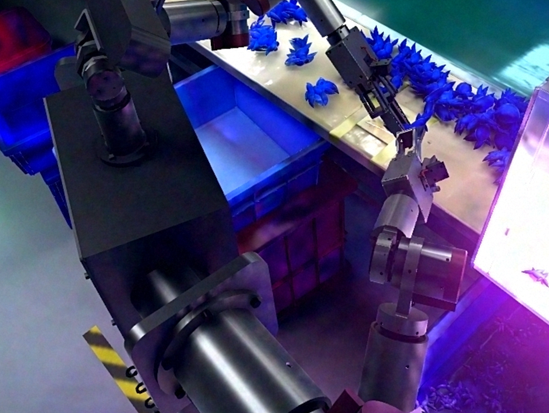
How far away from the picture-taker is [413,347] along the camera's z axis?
74.9 centimetres

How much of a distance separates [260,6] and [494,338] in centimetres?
81.2

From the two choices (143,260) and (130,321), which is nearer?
(143,260)

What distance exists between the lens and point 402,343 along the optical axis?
0.746 metres

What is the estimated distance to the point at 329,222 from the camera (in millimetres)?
1753

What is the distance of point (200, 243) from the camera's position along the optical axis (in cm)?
64.6

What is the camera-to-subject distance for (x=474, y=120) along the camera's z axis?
1201mm

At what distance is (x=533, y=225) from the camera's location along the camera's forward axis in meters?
1.020

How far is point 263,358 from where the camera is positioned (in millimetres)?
561

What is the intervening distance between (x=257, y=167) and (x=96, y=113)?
1.094 meters

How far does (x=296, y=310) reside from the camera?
1.927 metres

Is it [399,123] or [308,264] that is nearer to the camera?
[399,123]

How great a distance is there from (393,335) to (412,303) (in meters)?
0.046

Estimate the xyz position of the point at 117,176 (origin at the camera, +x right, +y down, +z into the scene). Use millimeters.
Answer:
(-175, -34, 654)

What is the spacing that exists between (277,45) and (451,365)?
815mm

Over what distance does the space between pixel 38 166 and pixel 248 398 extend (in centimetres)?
165.5

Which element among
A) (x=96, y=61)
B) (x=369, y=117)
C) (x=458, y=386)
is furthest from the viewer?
(x=369, y=117)

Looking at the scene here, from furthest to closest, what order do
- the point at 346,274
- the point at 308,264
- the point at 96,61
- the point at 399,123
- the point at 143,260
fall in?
the point at 346,274
the point at 308,264
the point at 399,123
the point at 143,260
the point at 96,61

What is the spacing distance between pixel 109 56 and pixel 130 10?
0.046 m

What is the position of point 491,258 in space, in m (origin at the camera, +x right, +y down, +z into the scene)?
(0.347, 0.083, 0.991)

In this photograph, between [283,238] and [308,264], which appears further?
[308,264]

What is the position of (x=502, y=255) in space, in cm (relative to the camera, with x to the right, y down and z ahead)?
(36.3, 7.8, 99.1)

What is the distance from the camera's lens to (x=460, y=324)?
1264mm
